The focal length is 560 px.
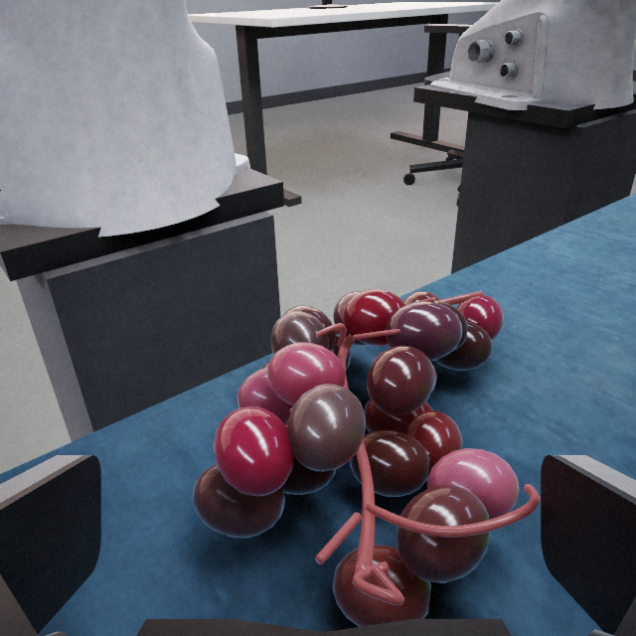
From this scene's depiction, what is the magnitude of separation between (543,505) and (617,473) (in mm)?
20

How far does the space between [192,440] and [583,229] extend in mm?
256

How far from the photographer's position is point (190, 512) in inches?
6.09

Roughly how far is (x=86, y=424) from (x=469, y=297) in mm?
266

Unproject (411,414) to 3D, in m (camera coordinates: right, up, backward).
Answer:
(0.027, -0.028, -0.163)

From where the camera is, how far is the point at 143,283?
0.321 meters

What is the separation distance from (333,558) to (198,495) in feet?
0.126

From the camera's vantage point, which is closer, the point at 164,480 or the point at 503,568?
the point at 503,568

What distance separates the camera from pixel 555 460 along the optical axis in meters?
0.102

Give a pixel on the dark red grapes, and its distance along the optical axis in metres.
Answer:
(267, 458), 0.119 metres

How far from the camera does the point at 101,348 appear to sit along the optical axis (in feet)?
1.054

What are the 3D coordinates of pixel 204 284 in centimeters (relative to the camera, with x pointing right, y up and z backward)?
(-7.1, 2.1, -34.7)

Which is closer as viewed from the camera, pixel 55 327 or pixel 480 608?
pixel 480 608

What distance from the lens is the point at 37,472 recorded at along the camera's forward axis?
0.301 feet

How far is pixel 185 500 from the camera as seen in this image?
0.158m

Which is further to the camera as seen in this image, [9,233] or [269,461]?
[9,233]

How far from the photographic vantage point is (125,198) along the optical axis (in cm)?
30.2

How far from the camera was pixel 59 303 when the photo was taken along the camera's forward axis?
0.296 metres
